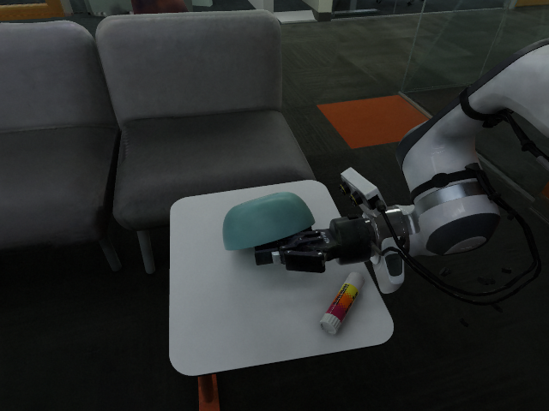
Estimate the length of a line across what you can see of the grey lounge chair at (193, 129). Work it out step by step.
Real size ~ 68.6 cm
Opposite edges: (119, 147), (281, 109)
Apparent size = sqrt((281 - 119)**2 + (147 - 109)**2) = 166 px
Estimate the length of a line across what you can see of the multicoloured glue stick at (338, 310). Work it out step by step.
Real size ~ 9.1 cm
Opposite edges: (325, 332), (353, 285)
Apparent size = sqrt((353 - 325)**2 + (332 - 285)**2) = 55 px
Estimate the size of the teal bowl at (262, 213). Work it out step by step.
Real size ~ 15.2 cm
Opposite edges: (222, 232), (307, 207)
Apparent size = sqrt((307 - 222)**2 + (232 - 207)**2) = 89 px
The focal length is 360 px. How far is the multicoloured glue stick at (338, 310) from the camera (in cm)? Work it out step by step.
Distance from the camera = focal length * real size / apparent size = 360 * 9.1 / 55 = 59.6 cm
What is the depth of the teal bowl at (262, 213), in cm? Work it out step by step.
Distance from the camera = focal length * real size / apparent size = 360 * 15.2 / 89 = 61.5 cm
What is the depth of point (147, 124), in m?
1.433
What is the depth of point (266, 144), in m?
1.305
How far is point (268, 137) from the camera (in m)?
1.344
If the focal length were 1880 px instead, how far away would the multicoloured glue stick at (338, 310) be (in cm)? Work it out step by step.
Distance from the camera = focal length * real size / apparent size = 1880 * 9.1 / 55 = 311.1 cm
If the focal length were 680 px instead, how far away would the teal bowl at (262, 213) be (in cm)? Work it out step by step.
Distance from the camera = focal length * real size / apparent size = 680 * 15.2 / 89 = 116.1 cm
